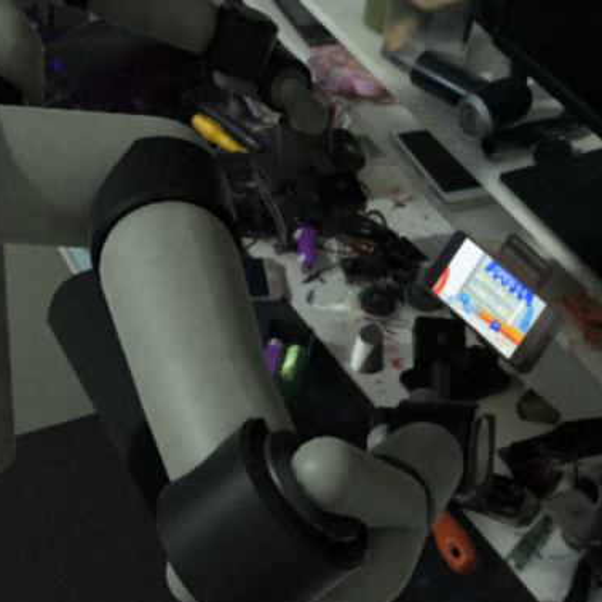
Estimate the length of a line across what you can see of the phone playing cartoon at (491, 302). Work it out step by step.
Physical span ≈ 7.7 cm
Edges: (470, 328), (516, 273)
Span in pixels = √((516 − 470)² + (328 − 273)²) = 72 px
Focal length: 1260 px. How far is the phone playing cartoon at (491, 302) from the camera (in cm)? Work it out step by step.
Distance = focal length × physical span / span in pixels = 1260 × 7.7 / 72 = 134.8 cm
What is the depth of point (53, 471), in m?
2.171
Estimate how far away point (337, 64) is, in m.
1.563
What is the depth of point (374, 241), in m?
1.530
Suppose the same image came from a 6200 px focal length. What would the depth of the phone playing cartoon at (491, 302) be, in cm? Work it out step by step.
Distance = focal length × physical span / span in pixels = 6200 × 7.7 / 72 = 663.1 cm
